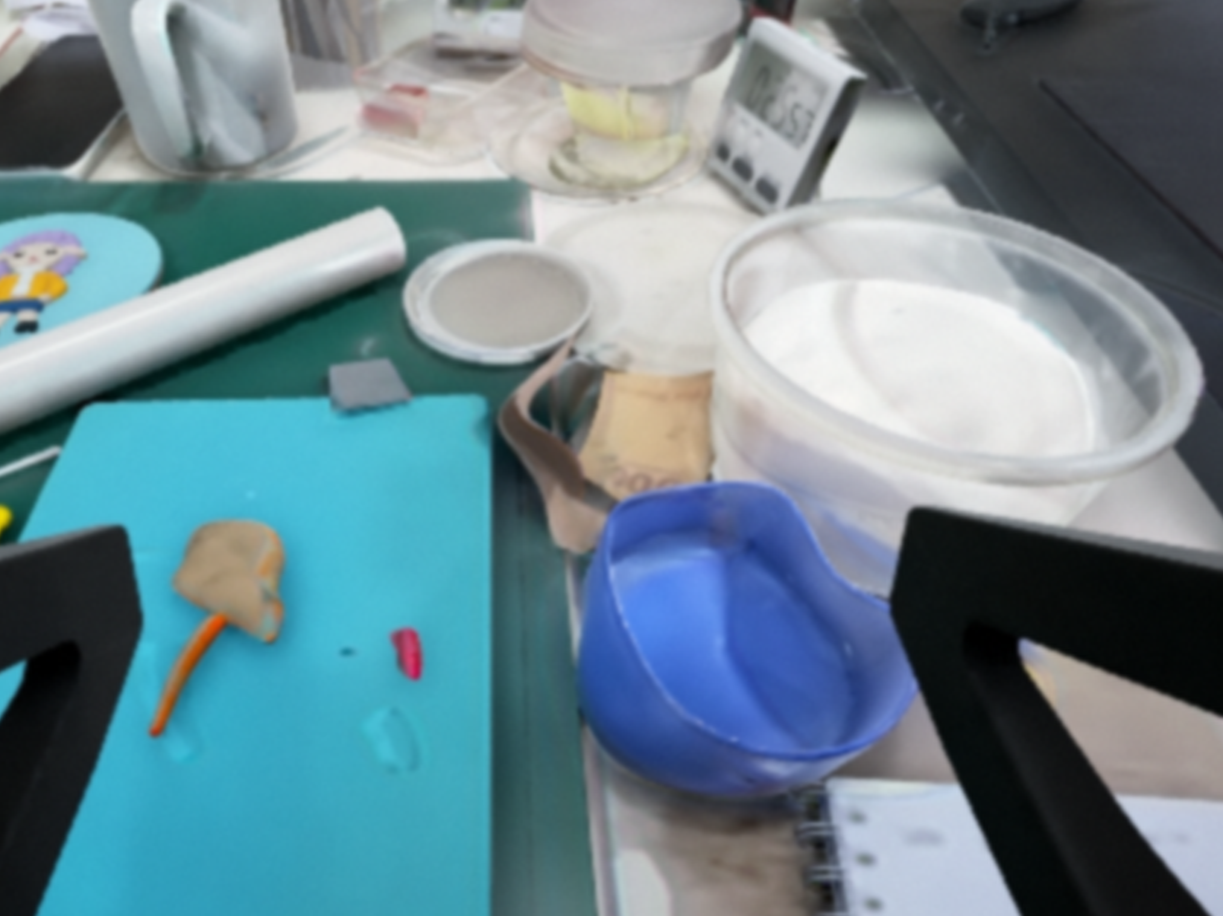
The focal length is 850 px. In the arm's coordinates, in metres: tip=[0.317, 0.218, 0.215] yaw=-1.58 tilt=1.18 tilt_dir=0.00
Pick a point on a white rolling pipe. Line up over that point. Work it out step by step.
White rolling pipe: pixel (24, 377)
Going straight down, the gripper lands at: (510, 893)
Error right in the picture ≈ -0.151 m
Error up in the picture ≈ 0.144 m
Picture right, in the arm's axes = (cos(yaw), sin(yaw)) = (cos(-1.58), sin(-1.58)) = (-0.009, -1.000)
Picture up, in the arm's axes = (-sin(yaw), cos(yaw)) = (1.000, -0.009)
Move = error right · picture right + error up · picture up = -0.151 · (-0.009, -1.000) + 0.144 · (1.000, -0.009) = (0.145, 0.150) m
Target = tip + move = (0.317, 0.218) + (0.145, 0.150) = (0.462, 0.368) m
Distance to move = √(0.145² + 0.150²) = 0.209 m
Lined up before the move (within 0.02 m)? 0.209 ≥ 0.02, so no
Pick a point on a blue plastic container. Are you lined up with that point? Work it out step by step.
Blue plastic container: pixel (737, 596)
Going straight down, the gripper lands at: (510, 893)
Error right in the picture ≈ 0.063 m
Error up in the picture ≈ 0.075 m
Picture right, in the arm's axes = (cos(yaw), sin(yaw)) = (cos(-1.58), sin(-1.58)) = (-0.009, -1.000)
Picture up, in the arm's axes = (-sin(yaw), cos(yaw)) = (1.000, -0.009)
Move = error right · picture right + error up · picture up = 0.063 · (-0.009, -1.000) + 0.075 · (1.000, -0.009) = (0.074, -0.064) m
Target = tip + move = (0.317, 0.218) + (0.074, -0.064) = (0.391, 0.154) m
Distance to move = √(0.074² + (-0.064)²) = 0.098 m
Lined up (within 0.02 m)? 0.098 ≥ 0.02, so no
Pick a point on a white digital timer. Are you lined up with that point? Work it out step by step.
White digital timer: pixel (801, 115)
Going straight down, the gripper lands at: (510, 893)
Error right in the picture ≈ 0.123 m
Error up in the picture ≈ 0.277 m
Picture right, in the arm's axes = (cos(yaw), sin(yaw)) = (cos(-1.58), sin(-1.58)) = (-0.009, -1.000)
Picture up, in the arm's axes = (-sin(yaw), cos(yaw)) = (1.000, -0.009)
Move = error right · picture right + error up · picture up = 0.123 · (-0.009, -1.000) + 0.277 · (1.000, -0.009) = (0.276, -0.125) m
Target = tip + move = (0.317, 0.218) + (0.276, -0.125) = (0.593, 0.093) m
Distance to move = √(0.276² + (-0.125)²) = 0.303 m
Lined up (within 0.02 m)? 0.303 ≥ 0.02, so no
